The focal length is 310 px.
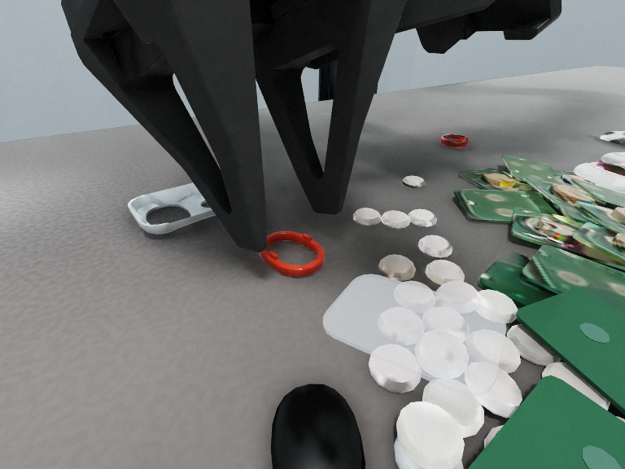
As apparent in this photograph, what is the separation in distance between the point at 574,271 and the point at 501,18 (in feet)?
0.439

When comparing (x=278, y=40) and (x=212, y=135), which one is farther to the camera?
(x=278, y=40)

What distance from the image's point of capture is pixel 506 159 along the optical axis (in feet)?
0.675

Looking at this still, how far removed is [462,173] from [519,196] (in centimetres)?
4.1

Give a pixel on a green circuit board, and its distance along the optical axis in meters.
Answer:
(601,335), 0.086 meters

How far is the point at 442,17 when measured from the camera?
0.422ft

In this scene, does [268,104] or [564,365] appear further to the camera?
[268,104]

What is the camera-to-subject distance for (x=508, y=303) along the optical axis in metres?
0.100

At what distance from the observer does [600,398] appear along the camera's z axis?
74 millimetres

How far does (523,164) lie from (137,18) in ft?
0.730

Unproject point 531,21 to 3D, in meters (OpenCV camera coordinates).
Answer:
(0.103, -0.100, 0.145)

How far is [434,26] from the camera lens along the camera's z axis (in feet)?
0.564

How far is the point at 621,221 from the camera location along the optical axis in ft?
0.440

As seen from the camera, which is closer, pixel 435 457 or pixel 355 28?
pixel 435 457

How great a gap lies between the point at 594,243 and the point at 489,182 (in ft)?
0.257

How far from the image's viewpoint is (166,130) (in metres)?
0.096

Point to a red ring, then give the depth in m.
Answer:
(284,235), 0.133 m

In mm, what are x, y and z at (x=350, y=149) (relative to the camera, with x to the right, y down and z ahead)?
(14, -31, 111)

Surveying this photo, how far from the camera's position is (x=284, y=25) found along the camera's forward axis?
0.113 m
